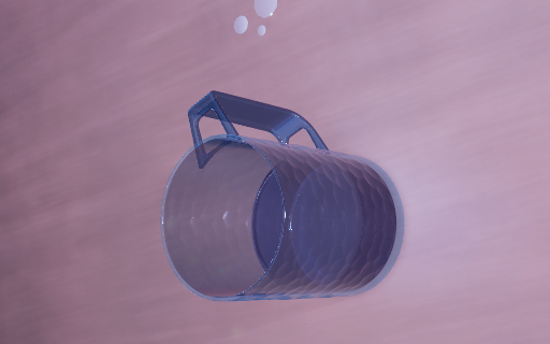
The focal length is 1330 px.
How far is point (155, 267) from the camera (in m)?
0.764
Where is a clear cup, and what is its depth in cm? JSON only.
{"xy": [258, 208], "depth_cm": 67.2}
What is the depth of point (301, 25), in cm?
70.7
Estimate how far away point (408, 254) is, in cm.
65.4
